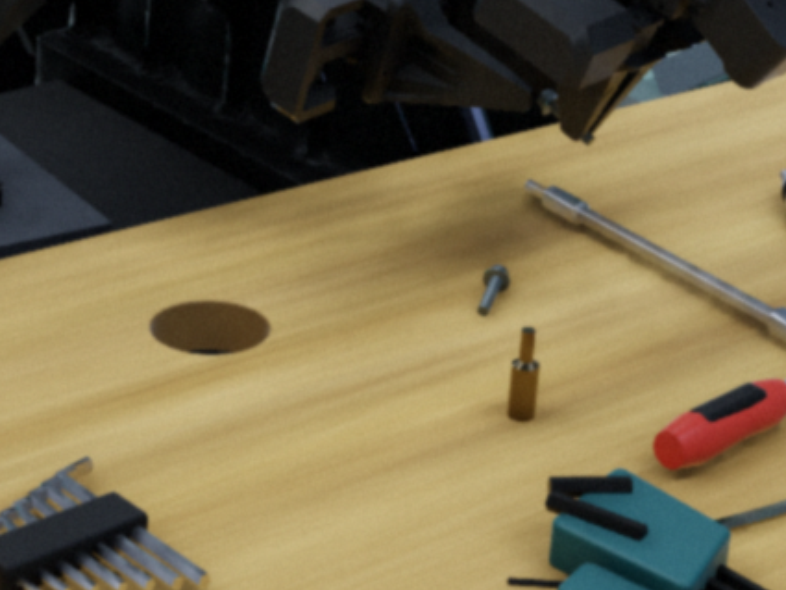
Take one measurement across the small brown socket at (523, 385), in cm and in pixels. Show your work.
True size ≈ 4.2 cm
Endpoints: (520, 421), (529, 327)
Size in pixels = √((529 − 520)² + (421 − 327)²) = 94 px
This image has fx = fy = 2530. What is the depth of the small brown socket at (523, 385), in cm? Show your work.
Distance = focal length × true size ÷ size in pixels = 2530 × 4.2 ÷ 94 = 113.0 cm
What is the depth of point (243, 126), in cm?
160.5
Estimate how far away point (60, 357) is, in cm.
108.5
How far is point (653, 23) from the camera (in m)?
1.12
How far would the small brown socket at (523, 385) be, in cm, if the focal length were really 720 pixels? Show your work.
Distance = focal length × true size ÷ size in pixels = 720 × 4.2 ÷ 94 = 32.2 cm
